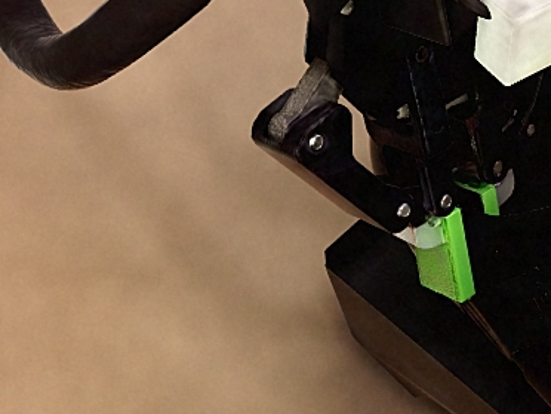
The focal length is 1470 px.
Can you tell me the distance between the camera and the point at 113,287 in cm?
71.9

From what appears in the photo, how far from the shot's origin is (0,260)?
0.735 metres

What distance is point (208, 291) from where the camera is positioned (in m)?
0.710

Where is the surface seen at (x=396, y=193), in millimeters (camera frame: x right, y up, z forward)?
(40, 4, 488)

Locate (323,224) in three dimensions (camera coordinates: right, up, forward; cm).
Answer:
(2.3, -0.9, 71.6)

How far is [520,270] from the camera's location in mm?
514

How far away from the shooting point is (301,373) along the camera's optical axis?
26.96 inches

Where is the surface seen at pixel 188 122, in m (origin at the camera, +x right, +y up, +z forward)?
(-0.044, 0.043, 0.752)

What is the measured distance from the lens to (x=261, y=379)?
687mm

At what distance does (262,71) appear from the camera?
29.86 inches

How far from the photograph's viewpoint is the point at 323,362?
68.5cm

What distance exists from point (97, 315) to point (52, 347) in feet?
0.085

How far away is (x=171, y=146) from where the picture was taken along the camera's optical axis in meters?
0.748

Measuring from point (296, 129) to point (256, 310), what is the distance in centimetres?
25.2
